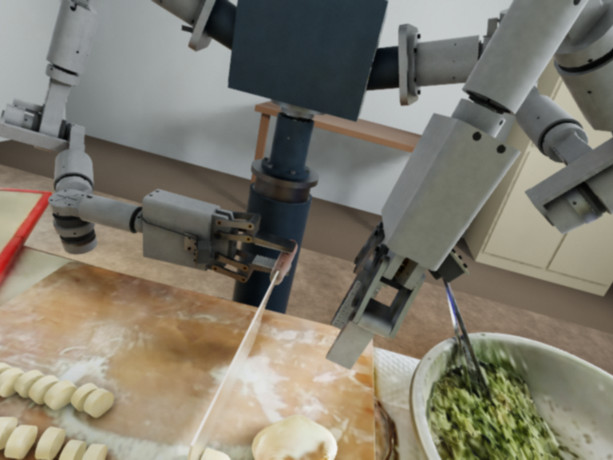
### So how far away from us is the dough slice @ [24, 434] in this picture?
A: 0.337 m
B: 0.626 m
A

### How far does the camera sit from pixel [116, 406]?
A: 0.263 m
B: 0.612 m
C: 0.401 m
C

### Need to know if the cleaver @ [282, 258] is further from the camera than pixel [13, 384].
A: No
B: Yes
B

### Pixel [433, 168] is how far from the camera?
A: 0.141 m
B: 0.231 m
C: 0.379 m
B

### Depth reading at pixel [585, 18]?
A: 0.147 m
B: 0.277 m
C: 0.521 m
B

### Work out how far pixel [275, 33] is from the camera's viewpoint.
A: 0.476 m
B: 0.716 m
B

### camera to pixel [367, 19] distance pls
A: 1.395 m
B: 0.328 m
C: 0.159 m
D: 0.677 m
D

